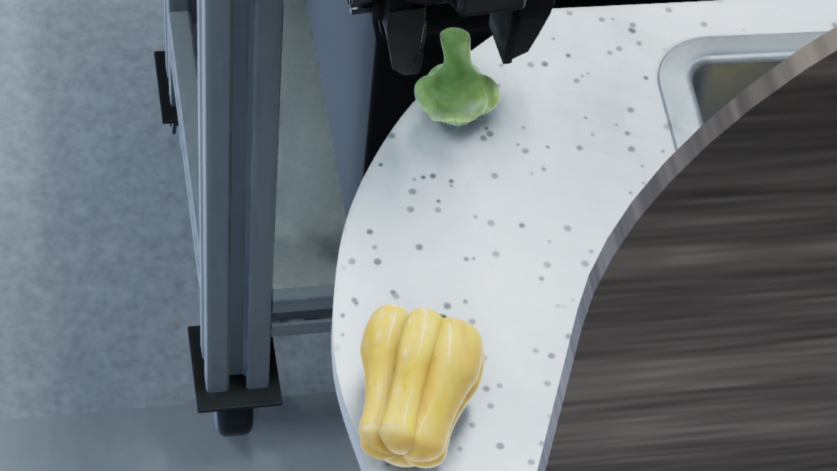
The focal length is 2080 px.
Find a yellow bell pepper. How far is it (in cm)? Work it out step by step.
Position in the image: (433, 388)
Opposite edges: (409, 467), (427, 308)
Size in pixels = sqrt((427 - 409)^2 + (467 - 308)^2) = 160 px
Actual size ≈ 6.2 cm
Distance = focal length * actual size / size in pixels = 2080 * 6.2 / 160 = 80.6 cm
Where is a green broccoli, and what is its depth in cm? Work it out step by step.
Position in the image: (461, 102)
Opposite edges: (416, 98), (475, 65)
Size in pixels = sqrt((475 - 416)^2 + (98 - 65)^2) = 68 px
Actual size ≈ 3.0 cm
Distance = focal length * actual size / size in pixels = 2080 * 3.0 / 68 = 91.8 cm
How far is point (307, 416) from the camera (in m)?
1.49
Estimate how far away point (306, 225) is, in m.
1.33
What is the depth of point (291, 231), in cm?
132.2
